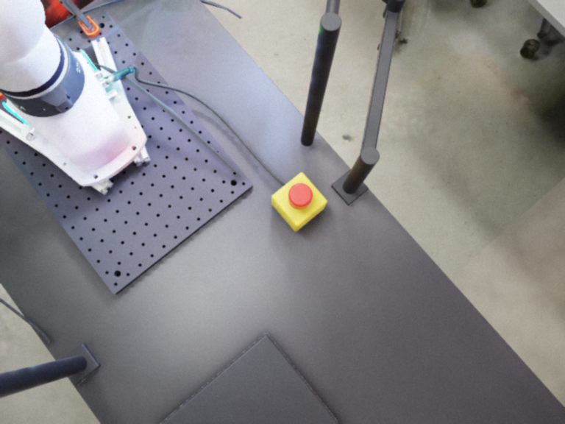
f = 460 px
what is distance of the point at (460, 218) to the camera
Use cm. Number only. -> 166
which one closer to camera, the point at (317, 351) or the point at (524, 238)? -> point at (317, 351)
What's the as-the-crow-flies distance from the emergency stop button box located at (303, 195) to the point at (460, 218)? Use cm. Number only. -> 109
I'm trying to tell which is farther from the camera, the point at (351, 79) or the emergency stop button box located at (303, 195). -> point at (351, 79)
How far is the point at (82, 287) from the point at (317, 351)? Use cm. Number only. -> 42
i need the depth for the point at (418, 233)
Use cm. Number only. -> 165
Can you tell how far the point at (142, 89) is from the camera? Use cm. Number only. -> 80
